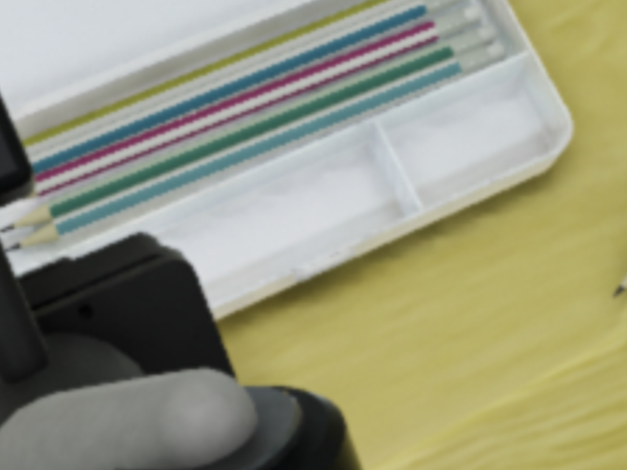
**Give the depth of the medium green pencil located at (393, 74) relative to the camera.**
Its depth is about 0.568 m.

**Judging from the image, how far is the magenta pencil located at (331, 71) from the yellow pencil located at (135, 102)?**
Roughly 0.070 m.

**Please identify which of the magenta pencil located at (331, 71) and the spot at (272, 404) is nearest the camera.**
The spot at (272, 404) is closer to the camera.

